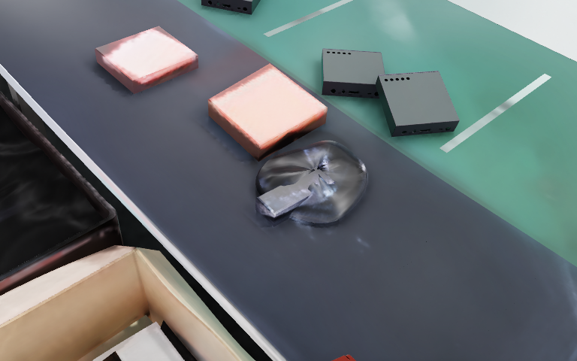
Prompt: Let me know the depth of the housing near 404,109. (in centimeters) A rough figure will do. Leave out the unit.
Response: 95

Prompt: Let me know the depth of the spot at pixel 47,204. (in centimeters) A rough figure will do. Leave out the unit.
Response: 121

Prompt: Let me know the depth of the spot at pixel 502,125. (in centimeters) A rough figure will do. Leave out the unit.
Response: 99

Prompt: Let me know the depth of the spot at pixel 431,58. (in centimeters) A rough figure will do. Leave out the unit.
Response: 112

Prompt: Let me know the depth of the spot at pixel 186,30. (in centimeters) A rough figure will do. Leave out the unit.
Response: 114

Prompt: Let me know the depth of the spot at pixel 418,55. (in centimeters) A rough figure will do. Leave out the unit.
Response: 113

